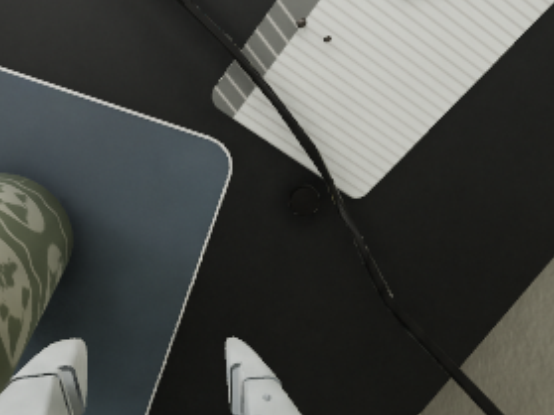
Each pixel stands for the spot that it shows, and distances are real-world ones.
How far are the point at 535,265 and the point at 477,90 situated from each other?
0.277ft

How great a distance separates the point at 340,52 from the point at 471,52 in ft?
0.167

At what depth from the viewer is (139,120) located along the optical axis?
16.4 cm

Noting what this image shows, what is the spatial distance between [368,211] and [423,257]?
3.4 cm

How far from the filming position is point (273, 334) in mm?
203

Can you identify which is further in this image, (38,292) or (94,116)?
(94,116)

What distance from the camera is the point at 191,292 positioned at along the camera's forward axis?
19.1cm

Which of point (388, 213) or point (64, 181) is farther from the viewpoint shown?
point (388, 213)

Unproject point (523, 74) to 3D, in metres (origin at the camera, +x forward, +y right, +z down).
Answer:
(0.184, 0.095, -0.053)

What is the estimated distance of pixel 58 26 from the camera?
150 millimetres

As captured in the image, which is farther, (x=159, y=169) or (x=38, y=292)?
(x=159, y=169)

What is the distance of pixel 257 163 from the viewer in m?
0.178

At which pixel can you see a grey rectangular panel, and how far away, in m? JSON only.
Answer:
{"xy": [447, 36], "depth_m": 0.174}

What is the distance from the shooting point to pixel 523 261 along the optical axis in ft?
0.688

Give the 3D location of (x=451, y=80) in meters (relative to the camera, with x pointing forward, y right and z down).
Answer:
(0.179, 0.067, -0.051)

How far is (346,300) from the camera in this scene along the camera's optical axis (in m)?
0.203

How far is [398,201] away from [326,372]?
0.089 meters

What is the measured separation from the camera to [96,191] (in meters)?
0.169
